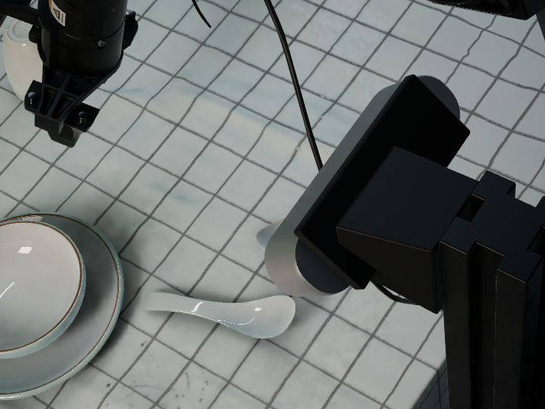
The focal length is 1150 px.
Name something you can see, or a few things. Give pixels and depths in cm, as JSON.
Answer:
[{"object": "plain spoon", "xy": [276, 316], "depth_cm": 94.9}]

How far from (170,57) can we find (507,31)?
32.5 centimetres

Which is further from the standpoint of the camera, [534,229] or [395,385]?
[395,385]

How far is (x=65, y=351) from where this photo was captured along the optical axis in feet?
3.159

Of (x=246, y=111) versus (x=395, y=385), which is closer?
(x=395, y=385)

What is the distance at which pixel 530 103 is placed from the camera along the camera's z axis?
1.037 metres

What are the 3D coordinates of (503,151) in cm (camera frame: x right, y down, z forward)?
(20.3, -4.7, 101.3)

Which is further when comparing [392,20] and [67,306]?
[392,20]

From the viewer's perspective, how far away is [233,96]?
1.090 metres

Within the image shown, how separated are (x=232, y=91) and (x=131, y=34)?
184 millimetres

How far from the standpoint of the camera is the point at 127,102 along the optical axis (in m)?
1.105

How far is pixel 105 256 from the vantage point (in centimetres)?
99.9

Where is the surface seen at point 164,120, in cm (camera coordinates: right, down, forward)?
(-10.2, -7.9, 109.1)

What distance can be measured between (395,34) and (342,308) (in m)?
0.298

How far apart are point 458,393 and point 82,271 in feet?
1.843

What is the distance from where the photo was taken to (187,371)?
94.5 cm

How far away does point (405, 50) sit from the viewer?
109.3 cm

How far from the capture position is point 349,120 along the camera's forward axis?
1.057m
